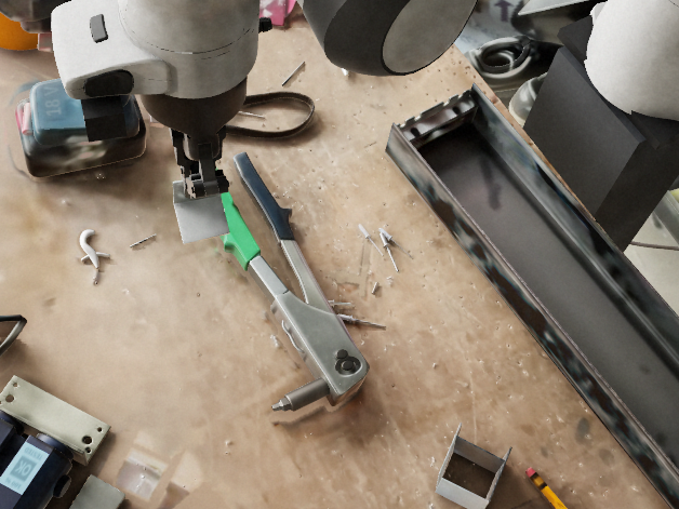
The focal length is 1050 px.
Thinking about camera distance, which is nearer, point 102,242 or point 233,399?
point 233,399

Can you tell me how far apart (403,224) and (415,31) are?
17.17 inches

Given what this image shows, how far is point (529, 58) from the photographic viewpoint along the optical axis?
2.15 metres

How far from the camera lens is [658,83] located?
106.2 cm

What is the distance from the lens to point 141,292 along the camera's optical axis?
0.94 meters

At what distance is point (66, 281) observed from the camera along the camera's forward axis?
93.2 centimetres

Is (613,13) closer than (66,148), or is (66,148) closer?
(66,148)

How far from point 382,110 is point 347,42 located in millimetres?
486

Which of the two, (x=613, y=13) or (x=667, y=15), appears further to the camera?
(x=613, y=13)

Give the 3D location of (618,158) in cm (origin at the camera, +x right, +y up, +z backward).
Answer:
(30.0, 10.3, -112.9)

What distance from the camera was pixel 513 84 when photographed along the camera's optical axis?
2173 millimetres

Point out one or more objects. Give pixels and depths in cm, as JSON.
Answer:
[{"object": "rivet gun", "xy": [323, 326], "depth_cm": 90.8}, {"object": "small metal plates", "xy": [208, 225], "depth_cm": 85.4}, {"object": "open grey box", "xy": [457, 444], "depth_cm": 88.2}, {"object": "yellow pencil", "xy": [559, 507], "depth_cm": 87.5}, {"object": "glasses", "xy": [2, 324], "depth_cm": 87.7}]

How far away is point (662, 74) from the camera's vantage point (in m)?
1.05

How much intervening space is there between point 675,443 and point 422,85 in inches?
17.06

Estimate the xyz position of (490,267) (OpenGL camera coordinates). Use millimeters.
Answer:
(139, -12, -967)

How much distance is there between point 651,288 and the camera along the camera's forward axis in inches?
37.13

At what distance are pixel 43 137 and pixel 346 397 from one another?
0.35 m

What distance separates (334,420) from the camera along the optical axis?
2.944 feet
